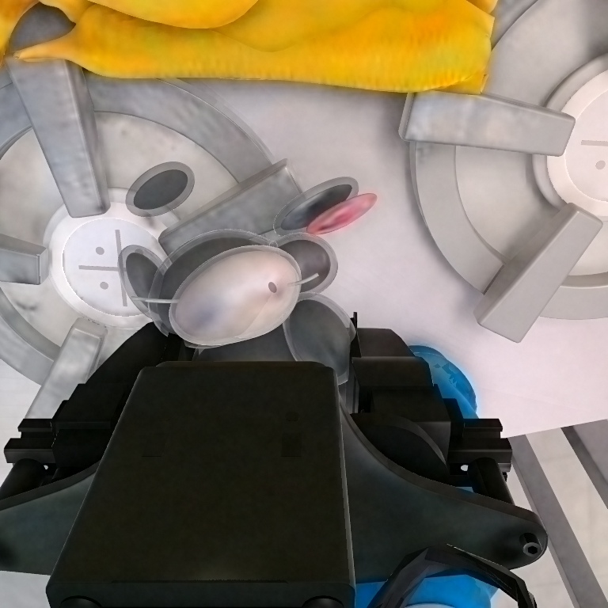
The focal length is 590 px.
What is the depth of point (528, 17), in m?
0.174
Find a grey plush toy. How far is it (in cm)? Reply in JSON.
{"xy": [234, 301], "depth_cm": 12.4}
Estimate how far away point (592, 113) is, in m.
0.177
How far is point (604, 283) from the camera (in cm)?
20.8
